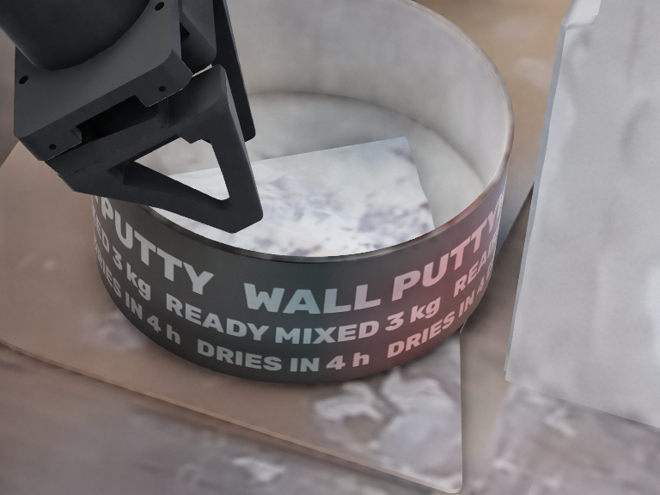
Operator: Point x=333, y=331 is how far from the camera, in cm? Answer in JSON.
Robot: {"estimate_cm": 90.5}
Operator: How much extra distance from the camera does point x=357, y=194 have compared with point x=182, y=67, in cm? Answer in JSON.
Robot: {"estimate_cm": 21.3}
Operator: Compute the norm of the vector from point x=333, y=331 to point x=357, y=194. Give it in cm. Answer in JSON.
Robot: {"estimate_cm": 9.7}
